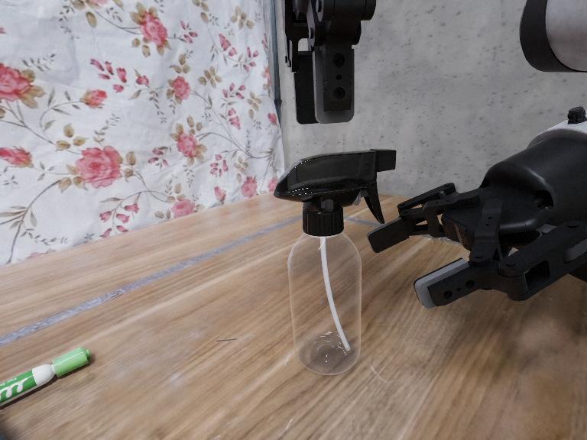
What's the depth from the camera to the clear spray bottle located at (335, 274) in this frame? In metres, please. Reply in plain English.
Looks like 0.209 metres.

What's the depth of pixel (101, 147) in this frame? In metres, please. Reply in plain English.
Looks like 0.583 metres.

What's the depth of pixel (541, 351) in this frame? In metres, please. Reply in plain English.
Looks like 0.256 metres.

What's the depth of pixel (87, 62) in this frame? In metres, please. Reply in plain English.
Looks like 0.560 metres.

